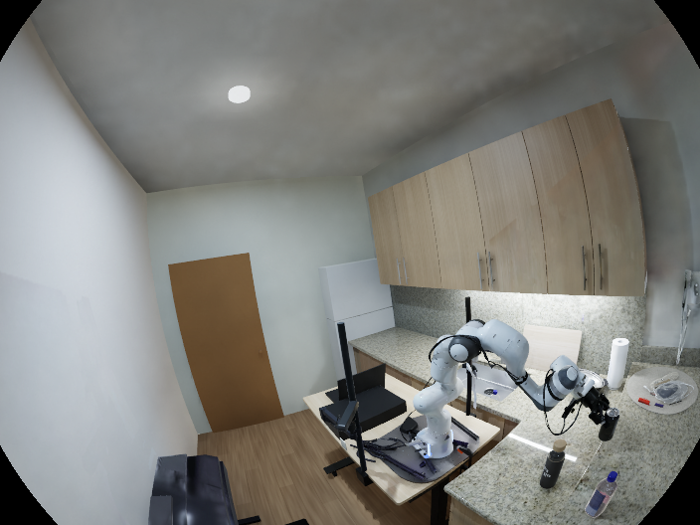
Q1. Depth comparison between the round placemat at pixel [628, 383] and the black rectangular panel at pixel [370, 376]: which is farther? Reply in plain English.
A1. The black rectangular panel is the farther one.

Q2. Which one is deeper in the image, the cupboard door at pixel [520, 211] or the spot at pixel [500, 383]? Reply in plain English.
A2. Farther: the spot at pixel [500, 383]

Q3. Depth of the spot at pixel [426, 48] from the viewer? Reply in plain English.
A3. Around 1.03 metres.

